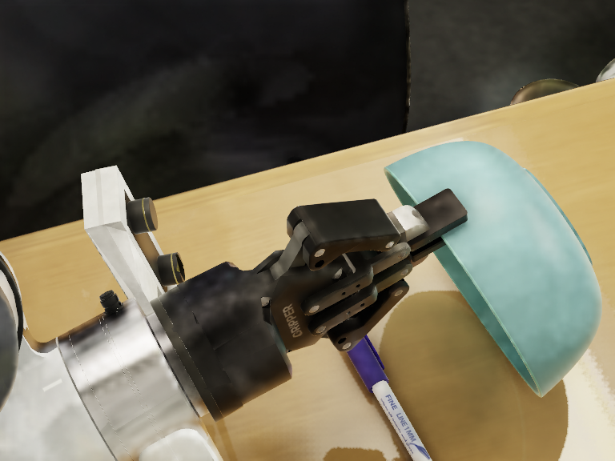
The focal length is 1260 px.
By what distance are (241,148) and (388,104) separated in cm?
13.8

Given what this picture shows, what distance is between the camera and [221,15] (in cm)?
100.7

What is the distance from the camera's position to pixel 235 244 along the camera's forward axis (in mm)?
902

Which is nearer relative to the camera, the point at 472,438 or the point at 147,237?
the point at 147,237

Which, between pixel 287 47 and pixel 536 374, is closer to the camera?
pixel 536 374

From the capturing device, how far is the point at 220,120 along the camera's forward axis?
1.11 metres

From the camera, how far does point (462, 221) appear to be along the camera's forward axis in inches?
27.57

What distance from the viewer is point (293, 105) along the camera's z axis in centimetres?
110.7

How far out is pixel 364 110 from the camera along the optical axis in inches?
43.50

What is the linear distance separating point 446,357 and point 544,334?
0.14 m

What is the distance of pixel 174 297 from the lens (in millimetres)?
672

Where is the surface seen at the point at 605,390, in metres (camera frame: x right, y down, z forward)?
(0.194, 0.105, 0.822)

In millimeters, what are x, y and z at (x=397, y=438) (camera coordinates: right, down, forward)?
(58, 133, 806)

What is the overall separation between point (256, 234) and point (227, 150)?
0.23 m

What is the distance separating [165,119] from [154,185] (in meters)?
0.06

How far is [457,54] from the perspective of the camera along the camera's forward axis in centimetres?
211.7

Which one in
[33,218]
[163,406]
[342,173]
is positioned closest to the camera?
[163,406]
